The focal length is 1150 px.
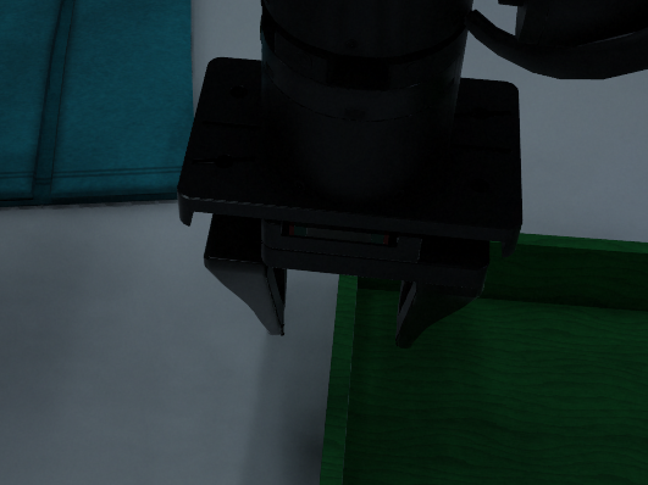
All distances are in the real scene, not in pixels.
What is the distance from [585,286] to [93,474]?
236 mm

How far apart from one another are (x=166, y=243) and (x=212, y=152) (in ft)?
0.773

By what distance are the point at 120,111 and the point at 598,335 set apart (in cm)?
28.9

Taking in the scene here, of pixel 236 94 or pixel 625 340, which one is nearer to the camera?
pixel 236 94

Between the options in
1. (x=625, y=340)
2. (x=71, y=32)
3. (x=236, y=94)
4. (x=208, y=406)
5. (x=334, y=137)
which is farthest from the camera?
(x=71, y=32)

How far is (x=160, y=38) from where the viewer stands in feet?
2.321

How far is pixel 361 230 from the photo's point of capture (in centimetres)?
33.8

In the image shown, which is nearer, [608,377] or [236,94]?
[236,94]

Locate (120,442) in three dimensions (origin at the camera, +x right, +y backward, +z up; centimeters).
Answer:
(-8.5, -47.9, -8.3)

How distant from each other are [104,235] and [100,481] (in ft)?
0.502

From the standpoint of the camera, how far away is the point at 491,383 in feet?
1.661

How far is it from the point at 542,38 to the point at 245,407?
0.261 m

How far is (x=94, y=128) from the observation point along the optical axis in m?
0.632

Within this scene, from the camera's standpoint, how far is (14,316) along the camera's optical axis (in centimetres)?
53.2

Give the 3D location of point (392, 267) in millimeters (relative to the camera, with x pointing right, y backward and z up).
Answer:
(20, -346, -7)

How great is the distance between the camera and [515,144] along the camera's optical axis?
35.3 centimetres

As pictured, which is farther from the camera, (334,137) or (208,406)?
(208,406)

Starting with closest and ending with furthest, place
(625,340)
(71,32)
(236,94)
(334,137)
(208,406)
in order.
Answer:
(334,137), (236,94), (208,406), (625,340), (71,32)

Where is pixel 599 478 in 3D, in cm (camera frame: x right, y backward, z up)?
(10.9, -47.0, -9.3)

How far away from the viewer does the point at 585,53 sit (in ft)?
0.904

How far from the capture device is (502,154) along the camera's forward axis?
35.0 cm

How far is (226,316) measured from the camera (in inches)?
21.17

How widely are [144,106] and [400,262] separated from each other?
0.340 metres
